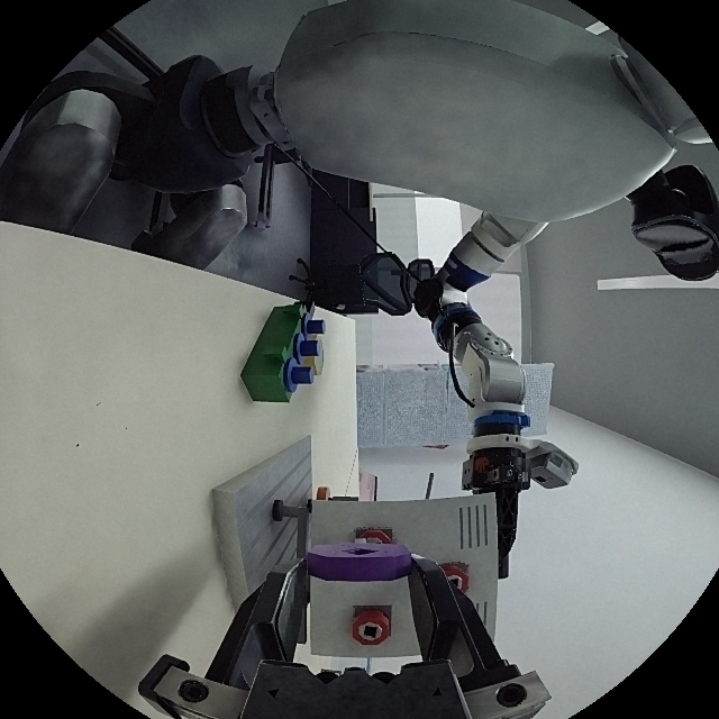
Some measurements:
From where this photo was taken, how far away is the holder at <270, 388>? 174 millimeters.
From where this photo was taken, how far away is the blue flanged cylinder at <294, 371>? 178 millimeters.
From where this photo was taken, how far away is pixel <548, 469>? 217 millimeters.
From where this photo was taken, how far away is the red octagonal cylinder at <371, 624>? 120 millimeters.
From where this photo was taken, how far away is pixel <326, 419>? 429 millimeters.
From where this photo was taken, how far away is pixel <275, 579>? 72 millimeters.
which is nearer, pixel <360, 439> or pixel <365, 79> Pixel <365, 79>.
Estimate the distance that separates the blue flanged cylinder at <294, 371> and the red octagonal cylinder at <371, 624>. 169 millimeters.
